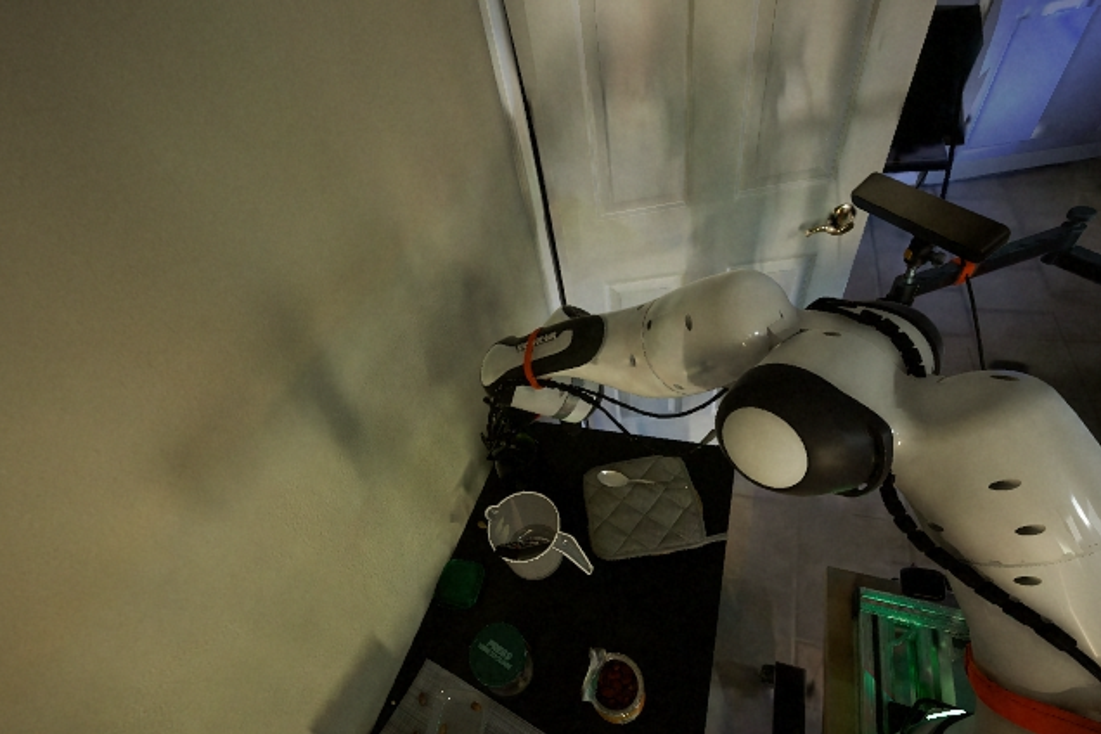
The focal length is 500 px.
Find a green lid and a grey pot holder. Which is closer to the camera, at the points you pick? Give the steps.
Green lid: pixel (508, 650), depth ≈ 74.0 cm
Grey pot holder: pixel (615, 532), depth ≈ 93.1 cm
Comparison: 74.0 < 93.1
Answer: green lid
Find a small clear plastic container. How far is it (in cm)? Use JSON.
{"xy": [459, 719], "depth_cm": 79.3}
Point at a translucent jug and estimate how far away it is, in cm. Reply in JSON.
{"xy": [537, 508], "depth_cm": 92.9}
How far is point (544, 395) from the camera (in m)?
0.695
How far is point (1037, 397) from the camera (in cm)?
30.6
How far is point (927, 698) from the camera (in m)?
0.659
